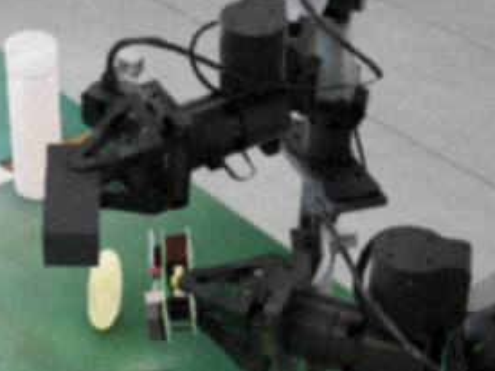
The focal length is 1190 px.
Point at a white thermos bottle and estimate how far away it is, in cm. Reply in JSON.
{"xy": [29, 146], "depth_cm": 148.7}
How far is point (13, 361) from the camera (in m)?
1.282
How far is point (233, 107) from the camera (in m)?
1.020
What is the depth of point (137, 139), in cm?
97.1
